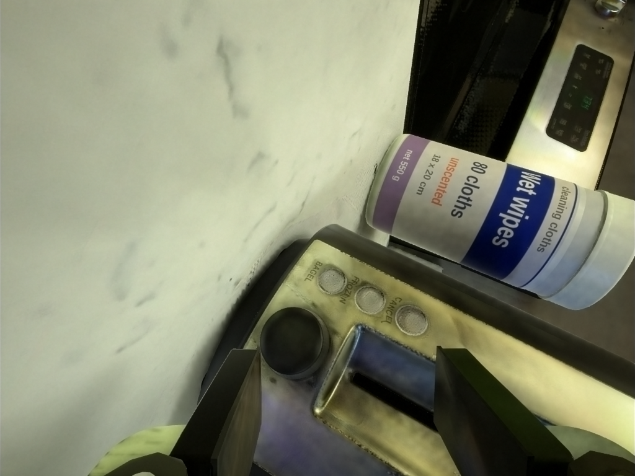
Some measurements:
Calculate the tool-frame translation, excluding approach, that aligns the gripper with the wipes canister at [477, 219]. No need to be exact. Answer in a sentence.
Shift 13 cm right and 3 cm up.
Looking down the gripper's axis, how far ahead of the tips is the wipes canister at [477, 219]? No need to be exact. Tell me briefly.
Looks like 20 cm.
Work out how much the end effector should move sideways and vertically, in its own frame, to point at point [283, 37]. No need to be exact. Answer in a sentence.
Move 2 cm left and 11 cm up.
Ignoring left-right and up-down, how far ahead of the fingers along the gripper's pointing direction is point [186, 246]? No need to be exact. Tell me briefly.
3 cm forward.
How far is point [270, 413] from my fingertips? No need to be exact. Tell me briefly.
6 cm in a straight line.
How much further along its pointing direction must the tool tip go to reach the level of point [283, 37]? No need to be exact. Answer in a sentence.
Point [283, 37] is 4 cm ahead.
